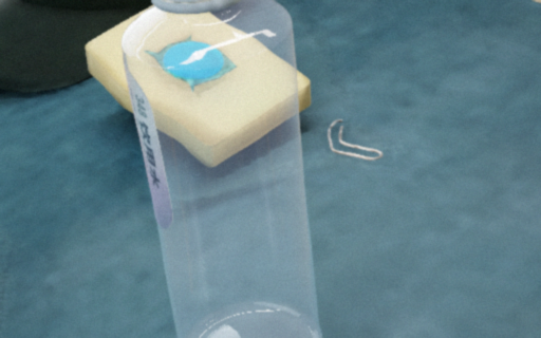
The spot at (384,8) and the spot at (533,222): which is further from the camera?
The spot at (384,8)
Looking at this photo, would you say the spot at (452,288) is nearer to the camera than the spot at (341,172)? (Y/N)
Y
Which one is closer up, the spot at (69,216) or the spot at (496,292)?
The spot at (496,292)
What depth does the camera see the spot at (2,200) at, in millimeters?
481 millimetres
